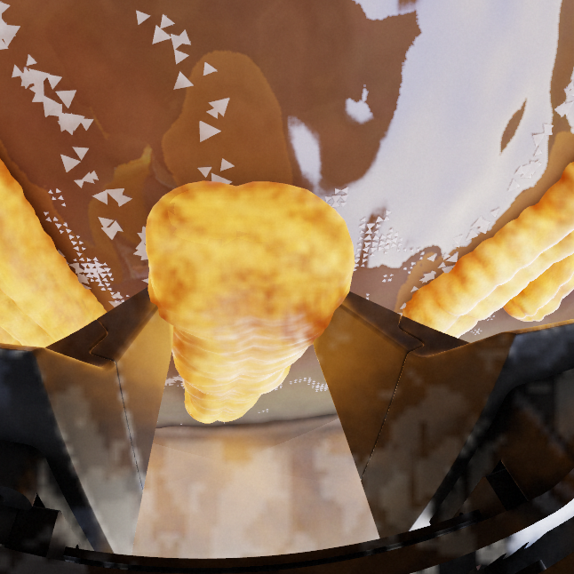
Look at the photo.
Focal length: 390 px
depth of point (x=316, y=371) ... 23.1 cm
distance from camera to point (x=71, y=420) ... 4.0 cm
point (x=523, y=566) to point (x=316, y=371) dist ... 19.6 cm
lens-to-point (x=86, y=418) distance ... 4.4 cm
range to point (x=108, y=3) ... 6.8 cm
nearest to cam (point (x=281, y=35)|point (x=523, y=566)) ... point (x=523, y=566)
